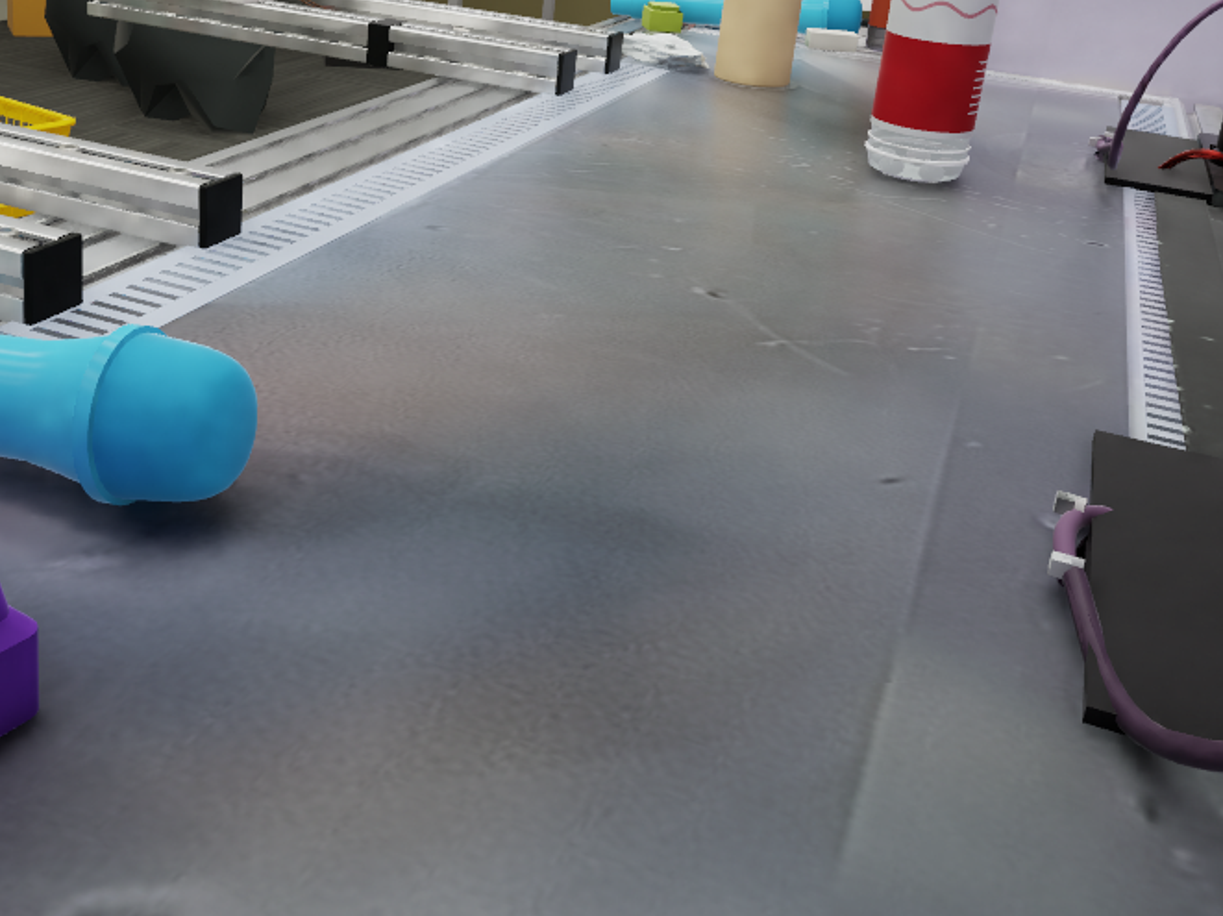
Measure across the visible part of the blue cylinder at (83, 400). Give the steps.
True size ≈ 4.2 cm
Edge pixels: (83, 338), (83, 489)
Apparent size = 489 − 338 = 151 px
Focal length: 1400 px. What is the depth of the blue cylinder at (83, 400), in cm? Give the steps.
Distance = focal length × true size / apparent size = 1400 × 4.2 / 151 = 38.9 cm
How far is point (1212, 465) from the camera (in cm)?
47.4
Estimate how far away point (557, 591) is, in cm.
37.2
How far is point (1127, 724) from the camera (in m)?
0.326
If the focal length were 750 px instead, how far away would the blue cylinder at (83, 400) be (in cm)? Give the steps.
Distance = focal length × true size / apparent size = 750 × 4.2 / 151 = 20.9 cm
